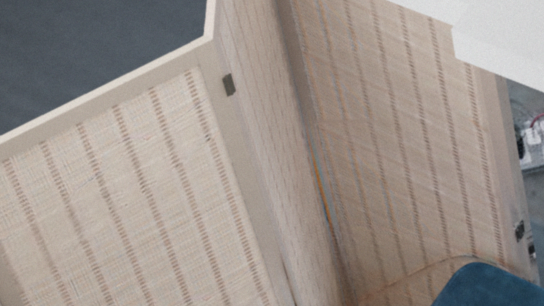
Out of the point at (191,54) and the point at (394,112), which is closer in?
The nearer one is the point at (191,54).
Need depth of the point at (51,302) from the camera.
Roughly 3.85 m from the viewpoint.
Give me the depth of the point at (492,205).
The camera is 4.27 m from the point at (492,205).
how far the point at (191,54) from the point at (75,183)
It's about 0.29 m.
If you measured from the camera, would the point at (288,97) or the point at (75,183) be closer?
I'd say the point at (75,183).
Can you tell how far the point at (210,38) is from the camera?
The depth is 3.61 m.
